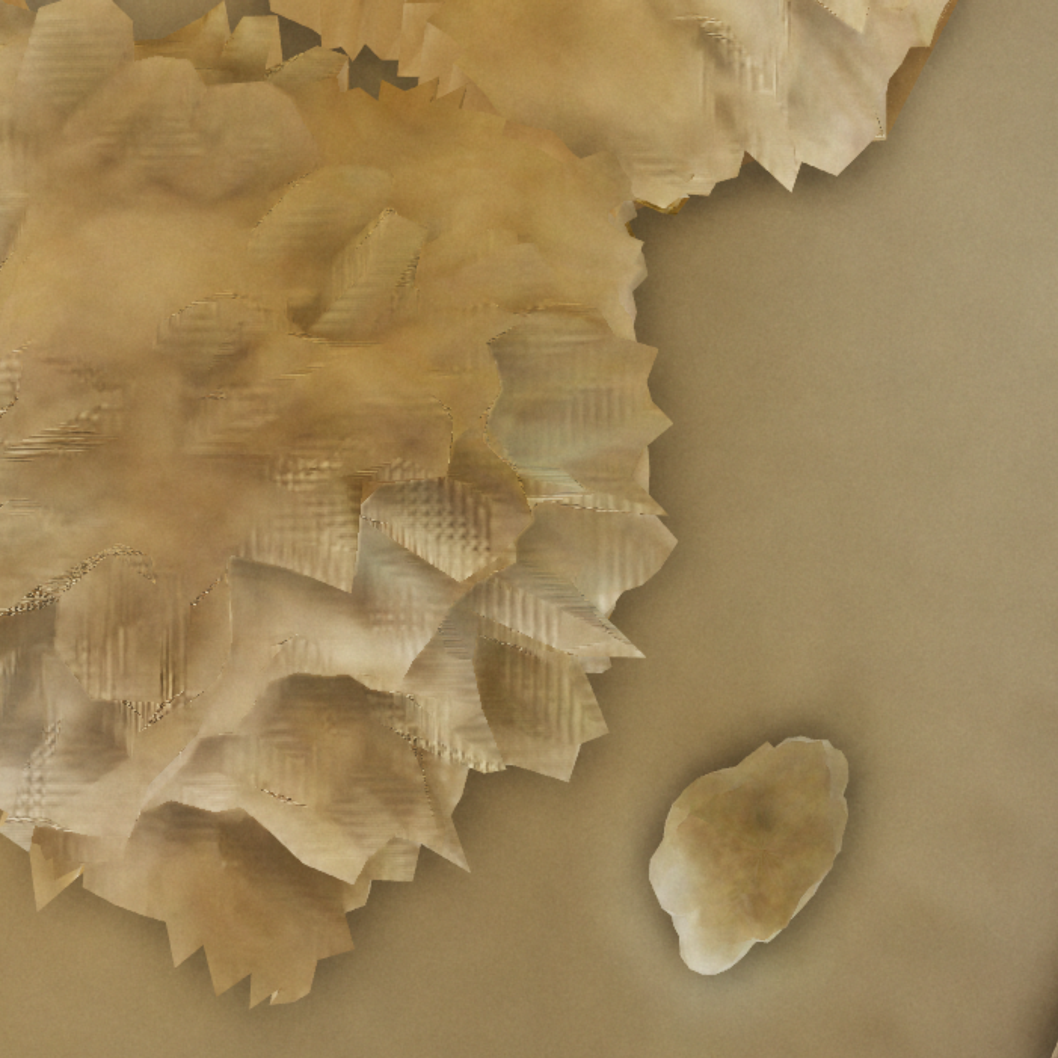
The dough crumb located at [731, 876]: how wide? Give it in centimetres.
1.6 centimetres, roughly.
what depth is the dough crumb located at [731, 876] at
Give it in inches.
Somewhere near 6.3 inches.
